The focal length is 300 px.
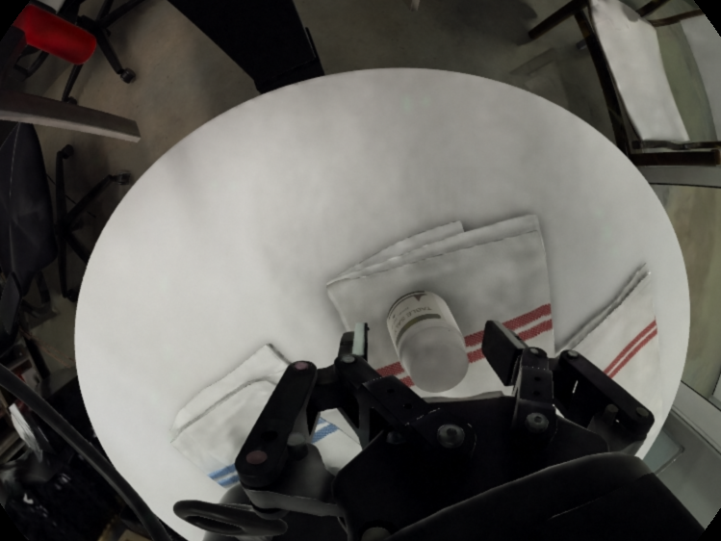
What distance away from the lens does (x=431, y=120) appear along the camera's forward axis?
176 millimetres

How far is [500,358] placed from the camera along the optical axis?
0.134 metres

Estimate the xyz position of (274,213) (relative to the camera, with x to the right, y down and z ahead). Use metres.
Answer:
(-0.058, -0.039, 0.191)

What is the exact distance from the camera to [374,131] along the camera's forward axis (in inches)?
7.01

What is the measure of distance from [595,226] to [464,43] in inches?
35.90

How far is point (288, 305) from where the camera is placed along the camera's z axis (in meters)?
0.206

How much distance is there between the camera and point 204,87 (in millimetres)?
771

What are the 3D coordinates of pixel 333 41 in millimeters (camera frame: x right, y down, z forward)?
(-87, -727, 743)

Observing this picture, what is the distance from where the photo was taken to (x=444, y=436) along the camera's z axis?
0.062 m

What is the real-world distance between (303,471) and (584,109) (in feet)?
4.229

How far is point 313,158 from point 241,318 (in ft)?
0.418

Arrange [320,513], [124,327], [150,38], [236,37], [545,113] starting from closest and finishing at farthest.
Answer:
[320,513] → [545,113] → [236,37] → [124,327] → [150,38]

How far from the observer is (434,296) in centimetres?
18.4

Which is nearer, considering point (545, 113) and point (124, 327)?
point (545, 113)

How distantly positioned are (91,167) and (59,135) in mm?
385

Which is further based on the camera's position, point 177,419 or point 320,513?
point 177,419

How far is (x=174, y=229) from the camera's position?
19.4cm
